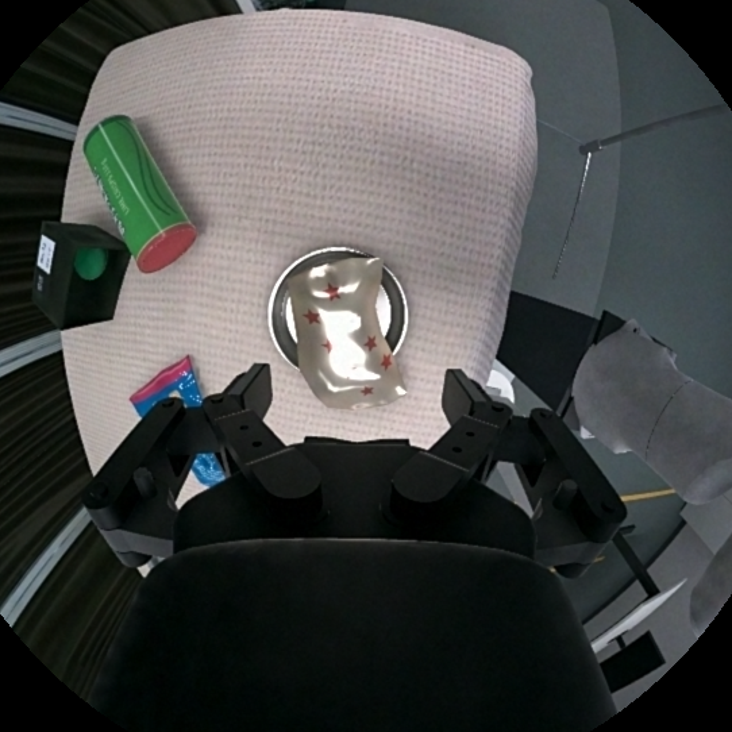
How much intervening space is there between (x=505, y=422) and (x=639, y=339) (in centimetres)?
35.3

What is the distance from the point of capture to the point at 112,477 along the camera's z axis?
2.20 inches

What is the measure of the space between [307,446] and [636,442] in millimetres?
356

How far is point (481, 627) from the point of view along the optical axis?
0.018 m

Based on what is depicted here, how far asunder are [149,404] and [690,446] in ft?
1.957

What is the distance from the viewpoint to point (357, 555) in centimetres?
2.4

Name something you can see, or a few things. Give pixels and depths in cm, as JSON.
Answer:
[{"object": "black open box", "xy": [50, 277], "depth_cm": 20.0}, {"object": "silver snack bag", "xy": [347, 377], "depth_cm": 28.7}, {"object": "green chip can", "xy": [149, 205], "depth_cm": 20.7}]

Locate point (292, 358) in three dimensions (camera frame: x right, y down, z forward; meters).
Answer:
(-0.078, -0.008, 0.317)

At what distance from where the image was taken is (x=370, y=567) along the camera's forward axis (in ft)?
0.076

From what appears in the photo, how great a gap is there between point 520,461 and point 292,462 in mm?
84

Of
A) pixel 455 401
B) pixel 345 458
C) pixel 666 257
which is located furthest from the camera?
pixel 666 257

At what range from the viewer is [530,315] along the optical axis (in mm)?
478

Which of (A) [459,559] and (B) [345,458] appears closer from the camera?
(A) [459,559]

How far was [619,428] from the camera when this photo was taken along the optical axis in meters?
0.268

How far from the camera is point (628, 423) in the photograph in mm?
249

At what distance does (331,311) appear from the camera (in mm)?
267

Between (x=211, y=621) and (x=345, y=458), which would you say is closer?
(x=211, y=621)

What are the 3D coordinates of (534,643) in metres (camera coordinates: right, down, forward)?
(0.015, 0.025, 0.016)
